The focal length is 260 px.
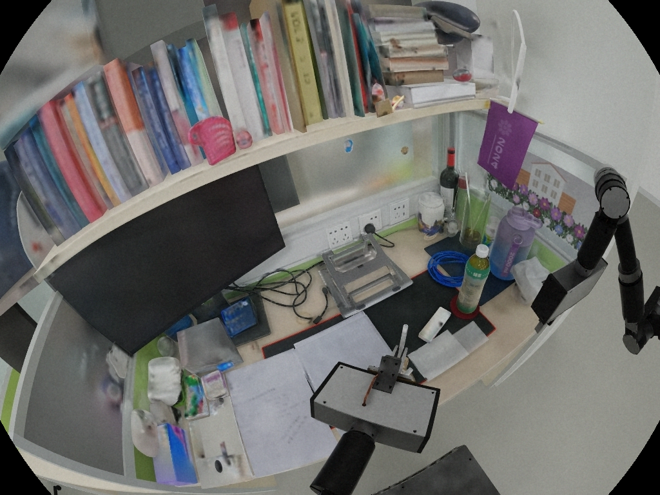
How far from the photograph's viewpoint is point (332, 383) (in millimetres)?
307

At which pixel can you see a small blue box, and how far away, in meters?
[238, 319], 0.691 meters

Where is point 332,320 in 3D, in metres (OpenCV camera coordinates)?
(0.006, 0.198, 0.682)

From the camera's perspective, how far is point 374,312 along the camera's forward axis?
0.67 m

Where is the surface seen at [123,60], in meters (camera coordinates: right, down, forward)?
(-0.350, -0.317, 0.249)

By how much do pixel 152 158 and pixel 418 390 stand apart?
547mm

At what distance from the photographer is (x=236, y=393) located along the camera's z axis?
552 mm

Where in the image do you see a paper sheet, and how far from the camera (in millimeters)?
(276, 379), 571 millimeters

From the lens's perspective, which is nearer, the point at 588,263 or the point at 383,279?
the point at 588,263

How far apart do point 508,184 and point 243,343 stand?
0.82m

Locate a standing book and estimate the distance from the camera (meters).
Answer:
[225,84], 0.318 meters

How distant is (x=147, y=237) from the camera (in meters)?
0.44

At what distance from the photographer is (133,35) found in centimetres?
22.9

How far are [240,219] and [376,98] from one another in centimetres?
40.3

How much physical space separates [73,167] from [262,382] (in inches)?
25.03

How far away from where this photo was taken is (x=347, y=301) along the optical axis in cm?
69.9

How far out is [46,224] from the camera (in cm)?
29.6

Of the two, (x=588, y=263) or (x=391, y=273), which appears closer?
(x=588, y=263)

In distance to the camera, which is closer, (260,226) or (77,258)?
(77,258)

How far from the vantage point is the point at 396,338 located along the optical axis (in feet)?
1.98
